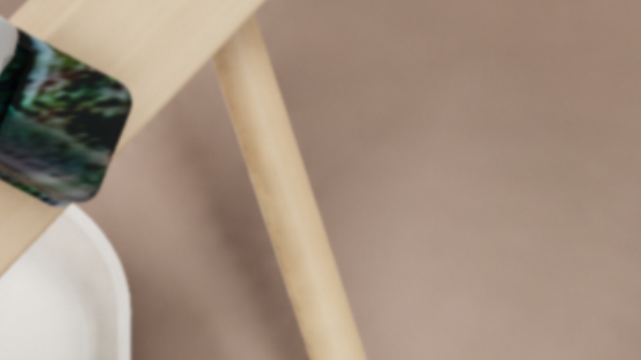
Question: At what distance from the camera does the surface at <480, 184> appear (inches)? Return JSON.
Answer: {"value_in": 29.7}

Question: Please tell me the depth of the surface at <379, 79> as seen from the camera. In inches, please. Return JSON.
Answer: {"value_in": 30.2}

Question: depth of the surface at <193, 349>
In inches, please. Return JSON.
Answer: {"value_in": 28.7}

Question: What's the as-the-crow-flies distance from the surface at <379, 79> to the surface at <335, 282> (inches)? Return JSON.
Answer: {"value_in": 3.3}

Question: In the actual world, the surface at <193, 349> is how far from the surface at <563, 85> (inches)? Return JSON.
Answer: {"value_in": 3.9}

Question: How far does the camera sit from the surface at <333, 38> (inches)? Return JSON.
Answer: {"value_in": 30.4}

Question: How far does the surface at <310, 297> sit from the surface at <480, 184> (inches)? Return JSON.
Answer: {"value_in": 2.9}

